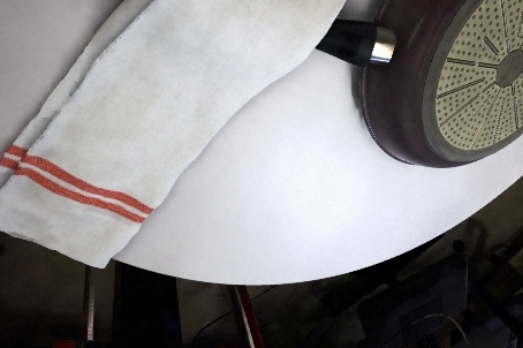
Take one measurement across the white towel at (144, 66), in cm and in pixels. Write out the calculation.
True size ≈ 13.8 cm
Endpoints: (101, 25), (215, 134)
Apparent size = √((215 - 101)² + (134 - 25)²) = 158 px
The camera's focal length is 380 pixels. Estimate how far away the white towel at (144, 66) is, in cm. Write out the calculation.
Distance = focal length × true size / apparent size = 380 × 13.8 / 158 = 33.2 cm
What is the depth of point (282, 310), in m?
1.838
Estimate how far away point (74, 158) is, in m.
0.351
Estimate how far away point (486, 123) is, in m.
0.447
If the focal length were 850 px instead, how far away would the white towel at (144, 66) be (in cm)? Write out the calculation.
Distance = focal length × true size / apparent size = 850 × 13.8 / 158 = 74.2 cm
